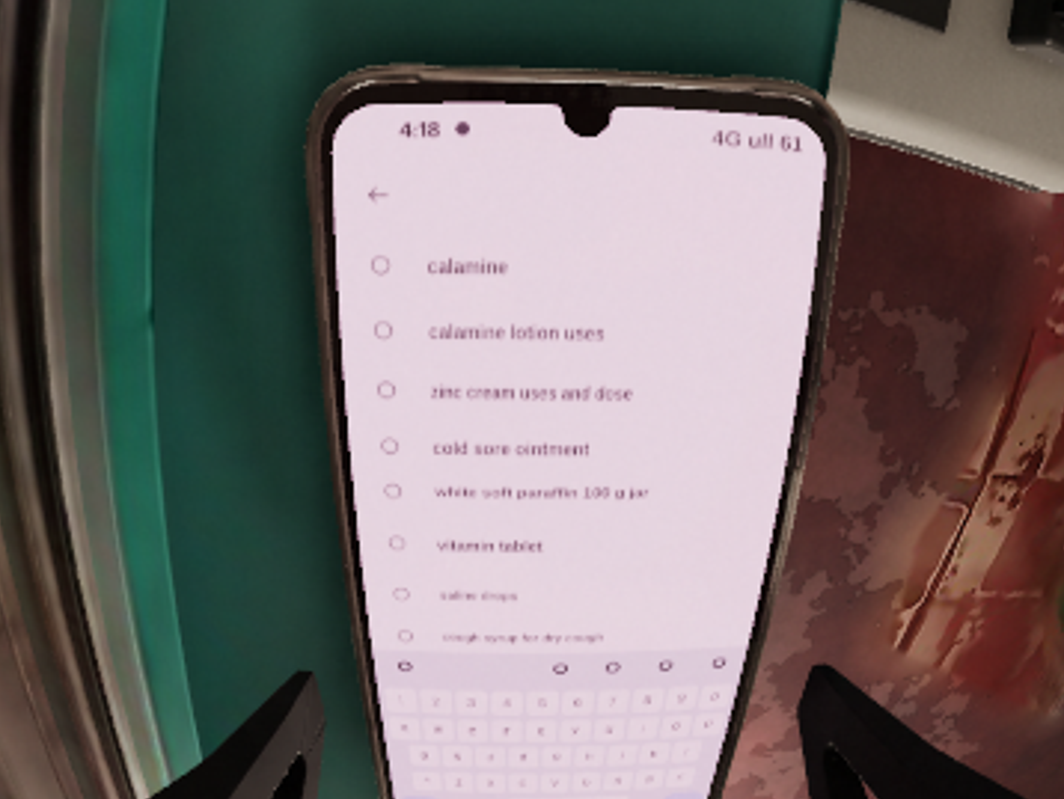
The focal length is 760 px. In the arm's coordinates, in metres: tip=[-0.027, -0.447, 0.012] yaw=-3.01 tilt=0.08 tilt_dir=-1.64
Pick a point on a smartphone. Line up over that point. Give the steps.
Smartphone: pixel (491, 545)
Going straight down, the gripper lands at: (563, 675)
Error right in the image ~ -0.012 m
Error up in the image ~ 0.031 m
Image right, in the arm's axes = (cos(yaw), sin(yaw)) = (cos(-3.01), sin(-3.01)) = (-0.991, -0.131)
Image up, in the arm's axes = (-sin(yaw), cos(yaw)) = (0.131, -0.991)
Move = error right * image right + error up * image up = -0.012 * (-0.991, -0.131) + 0.031 * (0.131, -0.991) = (0.016, -0.029) m
Target = tip + move = (-0.027, -0.447) + (0.016, -0.029) = (-0.011, -0.476) m
Distance to move = sqrt(0.016**2 + (-0.029)**2) = 0.033 m
Lined up before moving (within 0.02 m)? 0.033 >= 0.02, so no
